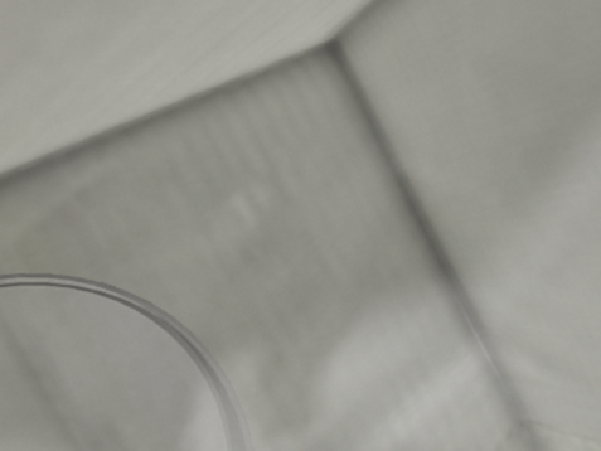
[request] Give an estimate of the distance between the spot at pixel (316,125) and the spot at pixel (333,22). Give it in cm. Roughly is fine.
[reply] 2 cm
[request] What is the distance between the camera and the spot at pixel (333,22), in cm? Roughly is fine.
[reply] 11 cm
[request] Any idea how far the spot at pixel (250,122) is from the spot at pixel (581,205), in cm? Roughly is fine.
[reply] 7 cm
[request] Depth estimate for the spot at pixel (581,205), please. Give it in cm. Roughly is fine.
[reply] 10 cm
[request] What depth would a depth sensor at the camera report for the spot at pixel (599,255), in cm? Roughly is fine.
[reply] 10 cm
